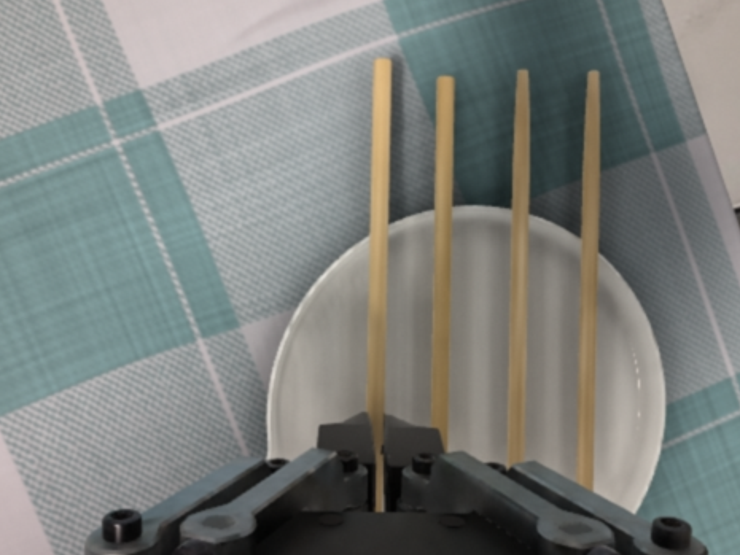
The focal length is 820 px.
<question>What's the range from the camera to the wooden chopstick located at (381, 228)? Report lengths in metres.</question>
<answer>About 0.221 metres</answer>
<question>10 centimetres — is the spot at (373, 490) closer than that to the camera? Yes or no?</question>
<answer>No</answer>
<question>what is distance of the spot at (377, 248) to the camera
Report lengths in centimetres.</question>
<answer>About 22.1 centimetres</answer>
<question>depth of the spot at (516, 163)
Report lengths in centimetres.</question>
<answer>About 23.9 centimetres</answer>
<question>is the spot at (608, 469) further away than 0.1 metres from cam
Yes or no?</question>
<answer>Yes</answer>
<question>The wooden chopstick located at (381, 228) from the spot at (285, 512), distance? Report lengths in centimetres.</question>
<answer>About 10.4 centimetres</answer>
